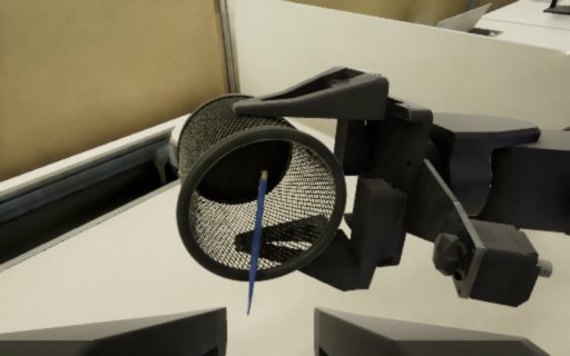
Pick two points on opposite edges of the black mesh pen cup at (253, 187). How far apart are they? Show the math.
Real span ≈ 8.3 cm
Edge pixels: (180, 186), (347, 189)
Apparent span = √((347 - 180)² + (189 - 186)²) = 167 px
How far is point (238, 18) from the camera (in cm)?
62.1
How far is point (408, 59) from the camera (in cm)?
42.0
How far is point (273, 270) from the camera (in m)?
0.183
